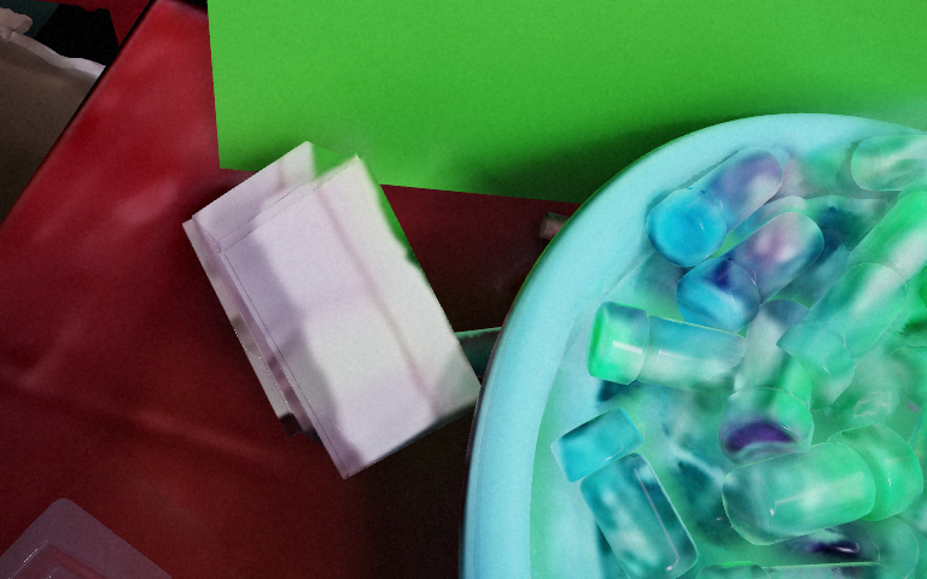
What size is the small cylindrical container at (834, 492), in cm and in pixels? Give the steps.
Real span ≈ 4.5 cm
Opposite edges: (724, 505), (918, 462)
Apparent span = √((918 - 724)² + (505 - 462)²) = 199 px
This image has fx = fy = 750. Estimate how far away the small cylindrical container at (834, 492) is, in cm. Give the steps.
Depth = focal length · real span / apparent span = 750 · 4.5 / 199 = 17.0 cm
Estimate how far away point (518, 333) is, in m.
0.191
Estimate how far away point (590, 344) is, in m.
0.208
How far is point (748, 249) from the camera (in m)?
0.215
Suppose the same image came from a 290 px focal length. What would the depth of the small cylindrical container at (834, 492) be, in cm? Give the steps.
Depth = focal length · real span / apparent span = 290 · 4.5 / 199 = 6.6 cm
